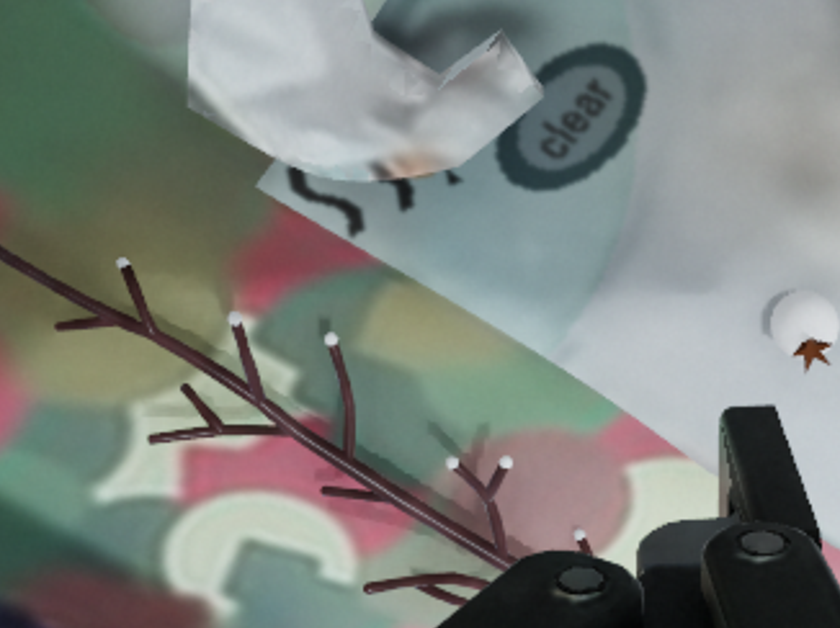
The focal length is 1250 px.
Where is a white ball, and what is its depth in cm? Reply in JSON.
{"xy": [797, 317], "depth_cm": 22.6}
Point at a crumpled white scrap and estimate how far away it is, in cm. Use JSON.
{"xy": [258, 24], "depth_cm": 19.9}
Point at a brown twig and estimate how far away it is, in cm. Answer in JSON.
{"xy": [295, 431], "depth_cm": 23.8}
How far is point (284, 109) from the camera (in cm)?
20.1
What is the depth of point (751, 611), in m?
0.110
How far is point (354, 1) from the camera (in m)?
0.198
